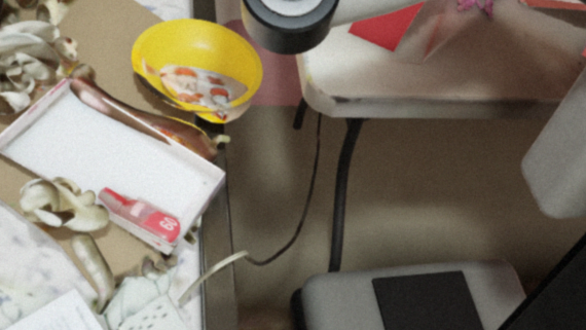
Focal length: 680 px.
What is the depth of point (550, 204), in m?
0.803
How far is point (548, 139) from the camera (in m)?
0.798
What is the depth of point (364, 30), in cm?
100.6
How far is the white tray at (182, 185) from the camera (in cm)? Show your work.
Physical size ≈ 29.7 cm
Opposite edges: (26, 111), (200, 215)
Apparent size = √((200 − 26)² + (215 − 111)²) = 203 px
Depth = focal length × physical size ÷ apparent size = 680 × 29.7 ÷ 203 = 99.5 cm
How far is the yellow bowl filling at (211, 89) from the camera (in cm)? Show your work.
Physical size ≈ 12.7 cm
Opposite edges: (160, 78), (241, 96)
Apparent size = √((241 − 160)² + (96 − 78)²) = 83 px
Depth = focal length × physical size ÷ apparent size = 680 × 12.7 ÷ 83 = 104.0 cm
